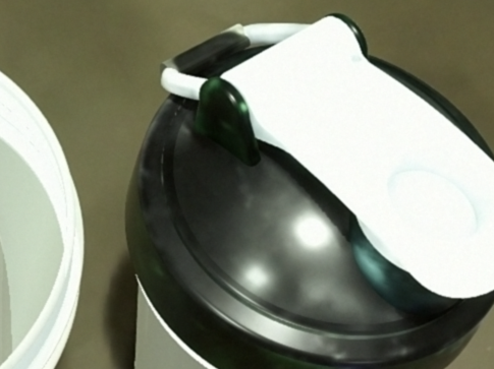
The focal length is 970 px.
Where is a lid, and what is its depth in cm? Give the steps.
Pixel: (257, 176)
Opposite edges: (166, 97), (466, 346)
Apparent size = √((466 - 166)² + (346 - 97)²) = 390 px
Real size ≈ 9.2 cm
Distance from the camera = focal length × real size / apparent size = 970 × 9.2 / 390 = 22.9 cm
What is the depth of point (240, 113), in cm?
21.8
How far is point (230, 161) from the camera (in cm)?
22.7
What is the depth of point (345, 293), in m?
0.214
